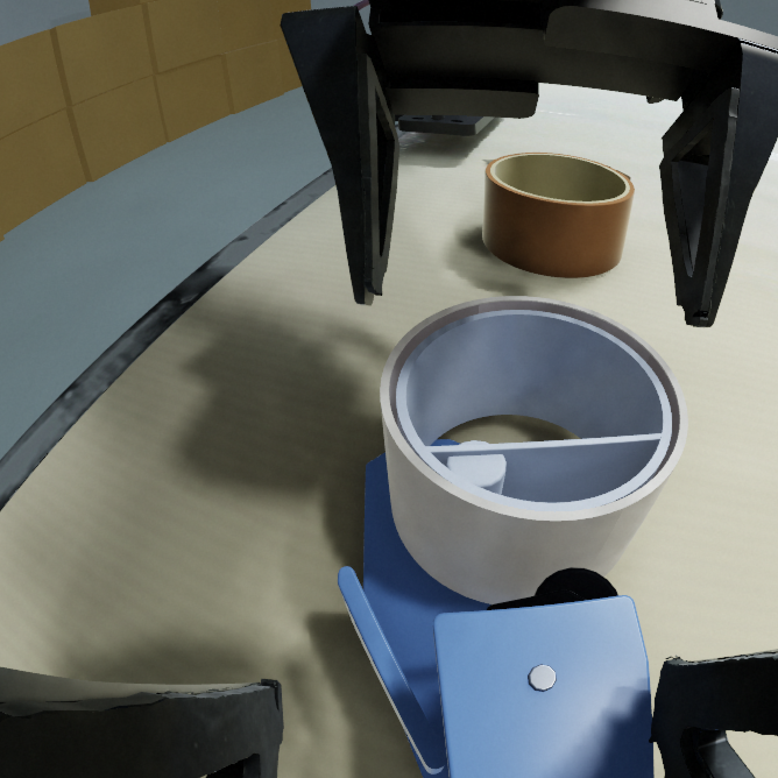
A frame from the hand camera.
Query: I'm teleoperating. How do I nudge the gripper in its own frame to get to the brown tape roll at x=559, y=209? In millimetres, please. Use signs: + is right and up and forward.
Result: [63, 157, 151]
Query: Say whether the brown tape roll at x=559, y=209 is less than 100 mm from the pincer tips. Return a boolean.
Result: false
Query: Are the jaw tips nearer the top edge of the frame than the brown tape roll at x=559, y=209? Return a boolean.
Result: false
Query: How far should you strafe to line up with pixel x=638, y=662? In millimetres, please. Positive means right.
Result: 30
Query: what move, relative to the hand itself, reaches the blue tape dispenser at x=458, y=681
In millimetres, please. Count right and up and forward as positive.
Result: [-2, 3, 9]
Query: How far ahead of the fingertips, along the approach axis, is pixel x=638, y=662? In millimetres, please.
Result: 8
